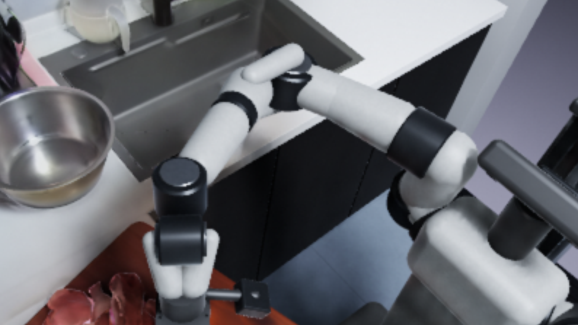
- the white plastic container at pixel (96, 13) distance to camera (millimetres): 1245
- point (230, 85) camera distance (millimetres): 769
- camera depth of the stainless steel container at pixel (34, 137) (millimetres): 1107
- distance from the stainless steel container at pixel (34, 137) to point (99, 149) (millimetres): 140
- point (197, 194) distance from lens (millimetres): 629
